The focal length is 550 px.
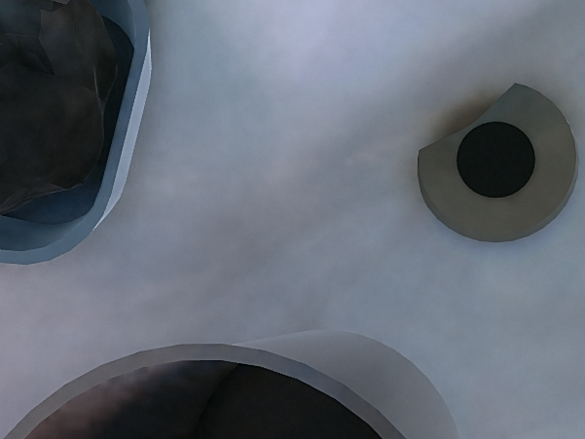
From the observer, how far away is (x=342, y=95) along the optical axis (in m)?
0.228

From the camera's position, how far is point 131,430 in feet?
0.437

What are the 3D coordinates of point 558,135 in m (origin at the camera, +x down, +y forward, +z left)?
(-0.039, 0.234, -0.121)

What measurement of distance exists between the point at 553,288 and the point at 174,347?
198 mm

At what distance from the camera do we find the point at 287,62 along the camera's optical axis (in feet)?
0.688

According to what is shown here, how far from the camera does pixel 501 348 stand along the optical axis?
0.233 m

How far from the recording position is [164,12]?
181 mm

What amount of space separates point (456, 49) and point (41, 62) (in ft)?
0.529

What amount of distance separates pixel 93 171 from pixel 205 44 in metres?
0.057

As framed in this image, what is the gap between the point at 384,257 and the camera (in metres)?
0.253

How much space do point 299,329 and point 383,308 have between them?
39 millimetres

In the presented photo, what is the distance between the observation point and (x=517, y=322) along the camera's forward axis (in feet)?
0.771

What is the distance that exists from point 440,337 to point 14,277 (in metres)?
0.161

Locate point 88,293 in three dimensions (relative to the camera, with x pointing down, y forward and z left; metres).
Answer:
(0.025, 0.206, 0.066)

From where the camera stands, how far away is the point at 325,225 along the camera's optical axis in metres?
0.247

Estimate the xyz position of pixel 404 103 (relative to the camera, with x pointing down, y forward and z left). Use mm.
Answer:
(-51, 240, -50)

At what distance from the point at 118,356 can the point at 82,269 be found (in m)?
0.034

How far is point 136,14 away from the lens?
0.150 m
